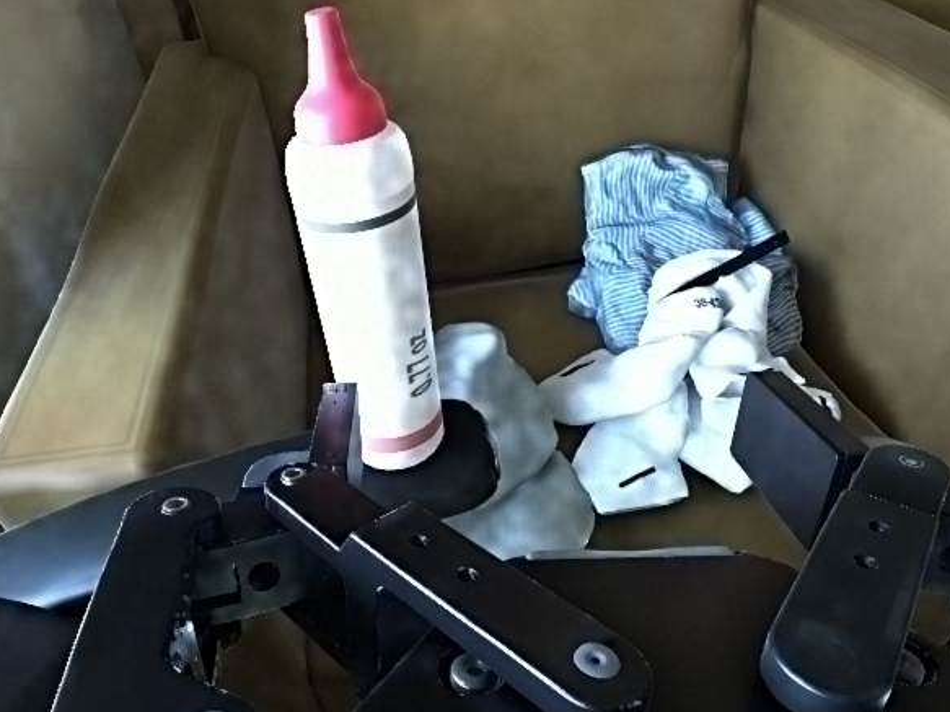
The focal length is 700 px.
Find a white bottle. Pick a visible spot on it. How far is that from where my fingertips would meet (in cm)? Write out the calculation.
Where the fingertips would meet: at (537, 394), depth ≈ 17.1 cm
White bottle: at (370, 230), depth ≈ 21.1 cm
Ahead = object depth − fingertip depth = 21.1 − 17.1 = 4.0 cm
Right of the fingertips ≈ -4.3 cm
Down from the fingertips ≈ -5.2 cm
Total distance = √(ahead² + right² + down²) = √(4.0² + (-4.3)² + (-5.2)²) = 7.8 cm
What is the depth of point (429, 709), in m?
0.077
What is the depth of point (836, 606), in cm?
8.0
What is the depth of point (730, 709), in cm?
7.6
